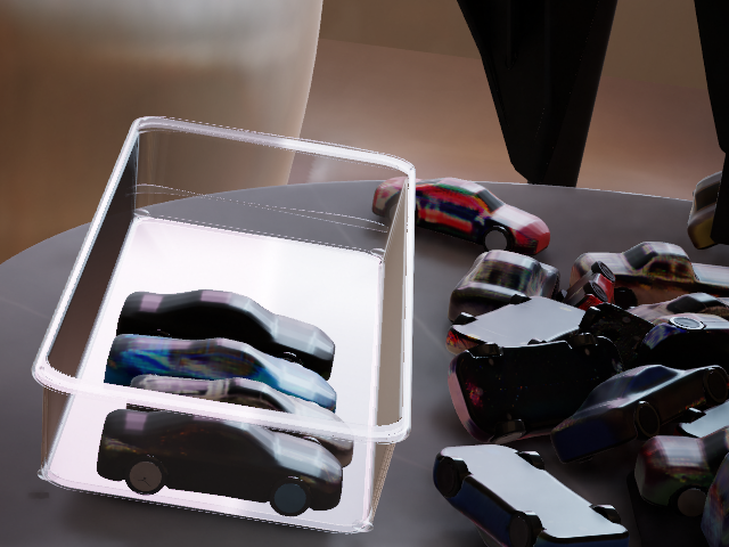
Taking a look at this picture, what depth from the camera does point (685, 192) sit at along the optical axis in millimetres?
2607

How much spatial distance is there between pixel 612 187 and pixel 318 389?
5.936ft

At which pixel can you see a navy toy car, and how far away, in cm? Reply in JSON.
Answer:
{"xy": [606, 424], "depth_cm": 77.9}

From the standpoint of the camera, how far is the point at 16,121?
163.5 cm

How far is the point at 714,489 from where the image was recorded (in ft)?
2.421

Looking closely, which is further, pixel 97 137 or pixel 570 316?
pixel 97 137

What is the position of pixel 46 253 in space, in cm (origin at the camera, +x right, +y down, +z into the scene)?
(-10.9, -0.7, 90.8)

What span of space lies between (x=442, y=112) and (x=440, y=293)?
71.46 inches

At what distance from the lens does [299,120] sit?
2126 millimetres

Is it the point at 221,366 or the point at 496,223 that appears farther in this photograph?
the point at 496,223

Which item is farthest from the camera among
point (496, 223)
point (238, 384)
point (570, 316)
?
point (496, 223)

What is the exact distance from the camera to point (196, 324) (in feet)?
2.675

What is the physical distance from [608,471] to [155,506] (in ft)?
0.505

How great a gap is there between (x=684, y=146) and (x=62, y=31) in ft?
4.093

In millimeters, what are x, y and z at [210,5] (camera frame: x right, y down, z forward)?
(-105, -182, 1797)

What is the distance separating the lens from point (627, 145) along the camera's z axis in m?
2.741

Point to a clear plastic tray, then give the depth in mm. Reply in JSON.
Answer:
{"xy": [334, 266], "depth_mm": 939}

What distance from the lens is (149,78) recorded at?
68.54 inches

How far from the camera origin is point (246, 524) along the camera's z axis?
72.2 centimetres
